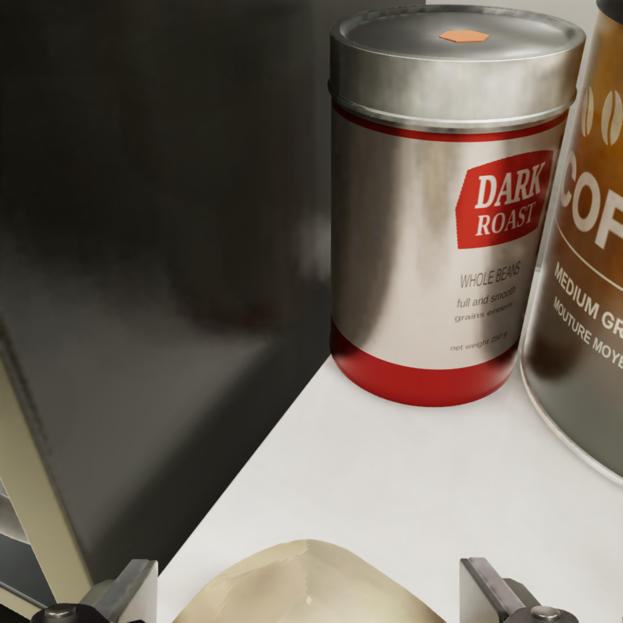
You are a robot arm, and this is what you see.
Which is nearest the camera out of pixel (337,255) and pixel (83,587)?
pixel (83,587)
Estimate the distance between the camera and pixel (78,480). Give it in m. No need to be exact.
0.19
Which is farther out, pixel (428,299) or pixel (31,365)?
pixel (428,299)
